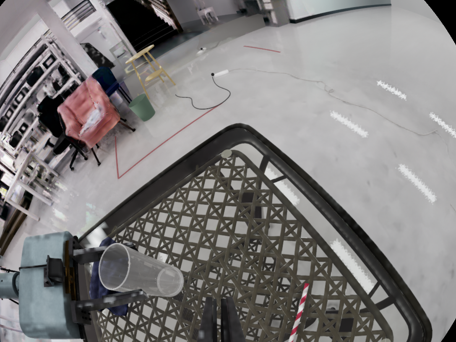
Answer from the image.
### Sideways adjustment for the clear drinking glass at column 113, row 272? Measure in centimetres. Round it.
Looks like 14 cm left.

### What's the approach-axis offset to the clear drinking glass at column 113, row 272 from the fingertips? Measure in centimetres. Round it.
Around 10 cm to go.

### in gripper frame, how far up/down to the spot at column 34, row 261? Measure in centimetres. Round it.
Shift 2 cm down.

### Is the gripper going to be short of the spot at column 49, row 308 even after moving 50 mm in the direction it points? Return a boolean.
False

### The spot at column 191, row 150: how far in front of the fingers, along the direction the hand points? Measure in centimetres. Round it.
About 35 cm.

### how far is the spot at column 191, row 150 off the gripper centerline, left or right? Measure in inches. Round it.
From here, 2 in left.

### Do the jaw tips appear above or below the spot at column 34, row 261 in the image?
The jaw tips appear below the spot at column 34, row 261 in the image.

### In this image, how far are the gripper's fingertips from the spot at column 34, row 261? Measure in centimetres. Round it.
26 cm.

